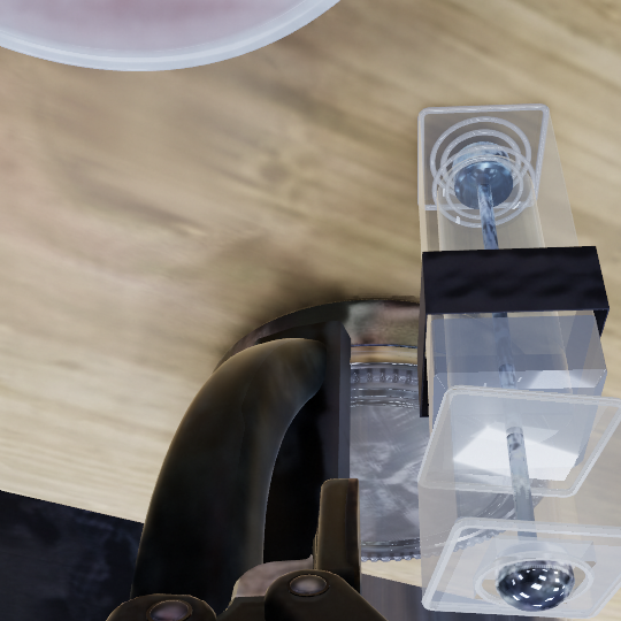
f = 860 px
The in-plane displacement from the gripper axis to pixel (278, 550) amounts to 6.0 cm left and 5.4 cm down.
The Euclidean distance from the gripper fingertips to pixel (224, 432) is 9.2 cm.
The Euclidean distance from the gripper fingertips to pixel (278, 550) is 11.6 cm.
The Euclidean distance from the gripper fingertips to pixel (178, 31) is 13.7 cm.
